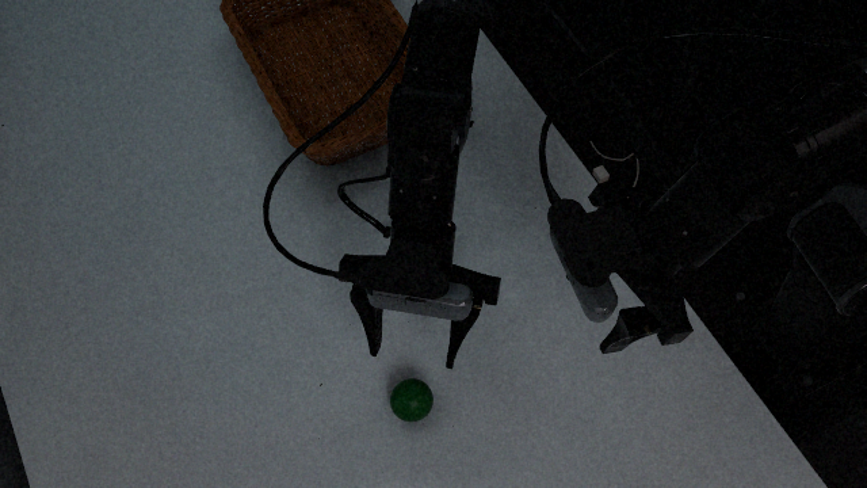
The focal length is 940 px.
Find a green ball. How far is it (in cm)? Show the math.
Pixel: (412, 392)
Endpoints: (395, 415), (426, 385)
Size in the image = sqrt((426 - 395)^2 + (415 - 385)^2) = 43 px
Physical size ≈ 4.2 cm
Distance from the camera = focal length * physical size / size in the image = 940 * 4.2 / 43 = 91.8 cm
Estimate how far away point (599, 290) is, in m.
0.68
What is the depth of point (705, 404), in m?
0.94
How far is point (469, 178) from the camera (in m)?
1.10
